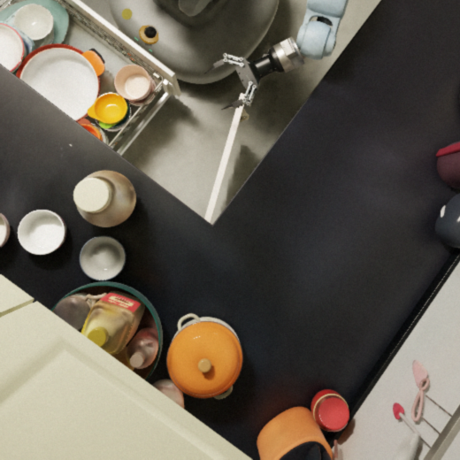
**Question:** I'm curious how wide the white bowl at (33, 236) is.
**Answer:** 0.1 m

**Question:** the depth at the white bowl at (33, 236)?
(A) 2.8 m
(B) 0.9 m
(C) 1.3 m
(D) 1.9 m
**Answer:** C

